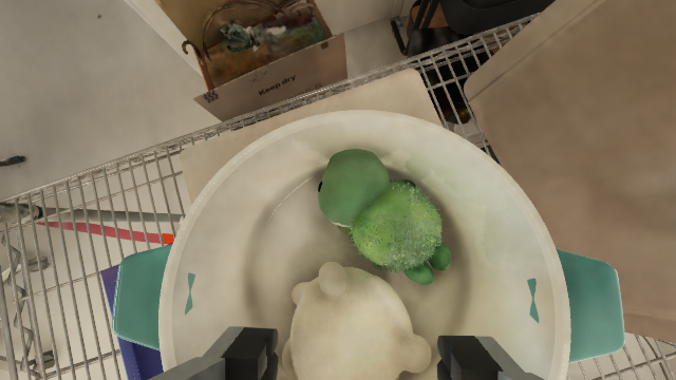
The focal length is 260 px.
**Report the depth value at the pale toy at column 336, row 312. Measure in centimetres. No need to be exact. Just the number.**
11

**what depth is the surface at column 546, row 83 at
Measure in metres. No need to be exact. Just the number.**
0.29

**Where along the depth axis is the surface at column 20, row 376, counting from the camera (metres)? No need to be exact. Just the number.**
1.06

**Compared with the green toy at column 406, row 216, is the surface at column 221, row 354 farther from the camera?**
no

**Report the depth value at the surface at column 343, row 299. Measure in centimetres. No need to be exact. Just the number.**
11

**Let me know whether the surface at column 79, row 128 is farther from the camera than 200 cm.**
no

